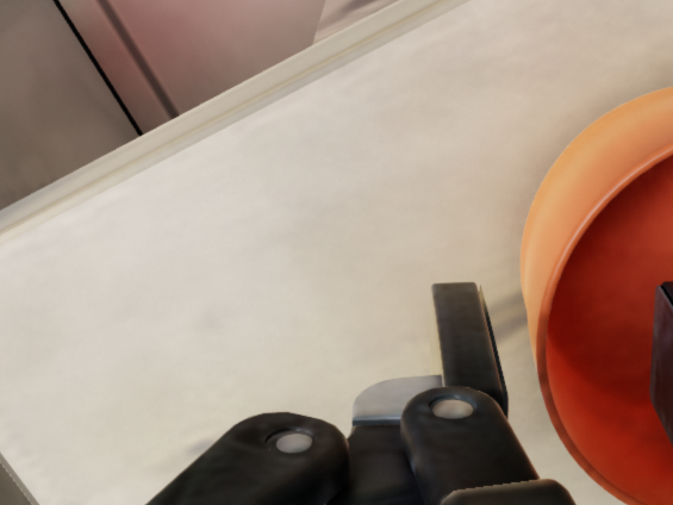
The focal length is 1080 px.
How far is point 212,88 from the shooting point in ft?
3.680

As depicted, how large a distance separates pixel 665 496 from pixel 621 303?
0.143 ft

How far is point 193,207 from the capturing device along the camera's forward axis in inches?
8.59

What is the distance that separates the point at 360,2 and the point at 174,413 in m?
0.606

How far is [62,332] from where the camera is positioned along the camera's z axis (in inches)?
8.99

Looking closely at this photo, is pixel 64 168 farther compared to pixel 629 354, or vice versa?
pixel 64 168

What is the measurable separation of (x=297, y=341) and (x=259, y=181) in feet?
0.116

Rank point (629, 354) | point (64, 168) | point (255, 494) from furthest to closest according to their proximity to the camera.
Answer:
point (64, 168) → point (629, 354) → point (255, 494)

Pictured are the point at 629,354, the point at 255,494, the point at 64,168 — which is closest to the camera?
the point at 255,494

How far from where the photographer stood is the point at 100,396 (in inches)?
9.18

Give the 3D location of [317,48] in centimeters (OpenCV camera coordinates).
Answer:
(-0.4, -4.3, 22.8)

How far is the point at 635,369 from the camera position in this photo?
220mm

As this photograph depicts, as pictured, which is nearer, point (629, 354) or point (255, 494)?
point (255, 494)

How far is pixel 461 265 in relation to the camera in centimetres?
22.1

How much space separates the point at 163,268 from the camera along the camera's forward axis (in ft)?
0.731

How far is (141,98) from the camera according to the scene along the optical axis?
3.698 ft

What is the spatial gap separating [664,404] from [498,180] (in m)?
0.067

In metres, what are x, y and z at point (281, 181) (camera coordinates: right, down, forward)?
(-0.011, -0.014, 0.216)

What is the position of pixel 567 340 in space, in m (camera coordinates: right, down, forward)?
(0.047, 0.018, 0.216)

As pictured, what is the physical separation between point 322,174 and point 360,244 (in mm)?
17

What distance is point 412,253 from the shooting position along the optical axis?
0.723ft

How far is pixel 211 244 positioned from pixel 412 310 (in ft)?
0.142
